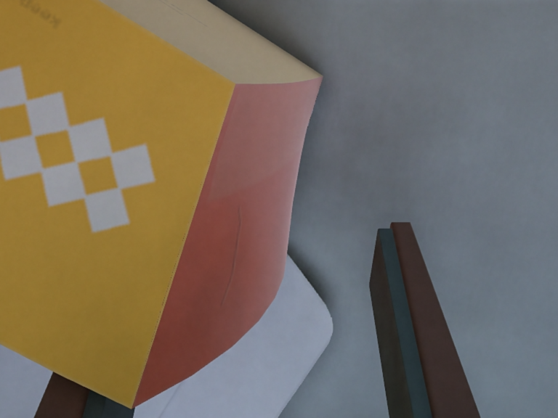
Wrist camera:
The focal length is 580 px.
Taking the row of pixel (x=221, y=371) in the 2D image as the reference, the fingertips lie above it.
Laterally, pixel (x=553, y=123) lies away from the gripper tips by 2.8 inches right.
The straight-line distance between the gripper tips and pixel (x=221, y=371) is 2.9 inches.
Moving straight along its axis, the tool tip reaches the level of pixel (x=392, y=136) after 1.5 inches.
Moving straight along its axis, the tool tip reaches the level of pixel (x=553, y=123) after 1.0 inches.
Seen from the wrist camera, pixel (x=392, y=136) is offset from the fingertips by 1.4 inches right.
